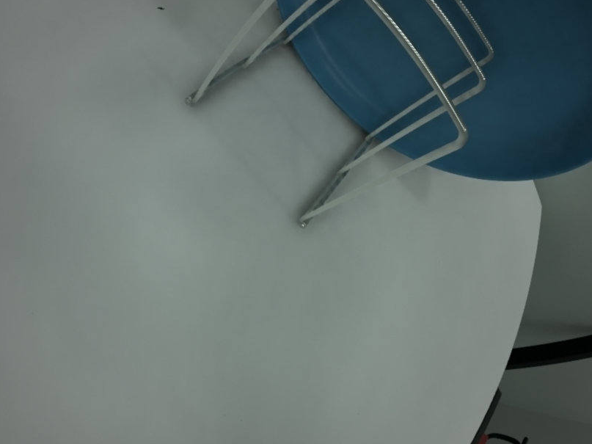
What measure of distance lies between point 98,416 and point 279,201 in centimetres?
13.9

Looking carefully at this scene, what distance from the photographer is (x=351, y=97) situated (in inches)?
6.53

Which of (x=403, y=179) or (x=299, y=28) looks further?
(x=403, y=179)

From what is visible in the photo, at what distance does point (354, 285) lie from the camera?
0.518 ft

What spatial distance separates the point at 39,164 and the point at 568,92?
0.823 ft

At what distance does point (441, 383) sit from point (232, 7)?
0.319 meters

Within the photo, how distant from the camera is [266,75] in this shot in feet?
0.482

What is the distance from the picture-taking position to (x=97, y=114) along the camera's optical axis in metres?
0.104

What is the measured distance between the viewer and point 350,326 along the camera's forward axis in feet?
0.503

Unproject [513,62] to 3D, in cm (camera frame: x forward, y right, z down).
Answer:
(9.8, 10.7, -8.3)

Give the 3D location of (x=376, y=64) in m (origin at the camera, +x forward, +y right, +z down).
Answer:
(0.149, 0.047, -0.095)

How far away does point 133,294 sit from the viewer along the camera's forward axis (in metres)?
0.105

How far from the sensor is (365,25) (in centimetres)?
13.4

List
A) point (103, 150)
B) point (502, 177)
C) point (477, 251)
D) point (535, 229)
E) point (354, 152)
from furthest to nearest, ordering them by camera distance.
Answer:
point (535, 229), point (477, 251), point (354, 152), point (502, 177), point (103, 150)

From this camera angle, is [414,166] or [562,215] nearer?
[414,166]

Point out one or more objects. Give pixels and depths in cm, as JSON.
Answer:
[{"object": "silver wire plate rack", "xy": [414, 53], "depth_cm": 4.9}]

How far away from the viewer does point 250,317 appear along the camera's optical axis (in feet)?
0.419

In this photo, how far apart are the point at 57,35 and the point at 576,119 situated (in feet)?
0.897
